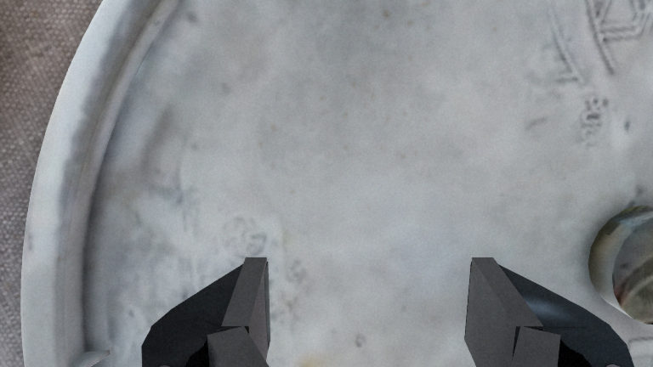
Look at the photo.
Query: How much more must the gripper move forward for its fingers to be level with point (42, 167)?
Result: 3.5 centimetres.
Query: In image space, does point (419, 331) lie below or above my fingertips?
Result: Below.
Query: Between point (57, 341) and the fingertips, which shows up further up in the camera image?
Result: The fingertips.
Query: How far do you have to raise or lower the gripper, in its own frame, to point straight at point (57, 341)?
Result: Down 3.5 centimetres.
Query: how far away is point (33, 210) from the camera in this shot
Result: 18.5 centimetres.
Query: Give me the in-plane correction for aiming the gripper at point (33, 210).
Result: Left 11.5 centimetres / up 1.4 centimetres.
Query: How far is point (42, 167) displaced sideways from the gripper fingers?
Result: Left 11.0 centimetres.
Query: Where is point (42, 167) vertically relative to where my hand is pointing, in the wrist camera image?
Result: Up 2.9 centimetres.
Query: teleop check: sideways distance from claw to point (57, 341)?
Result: Left 11.1 centimetres.
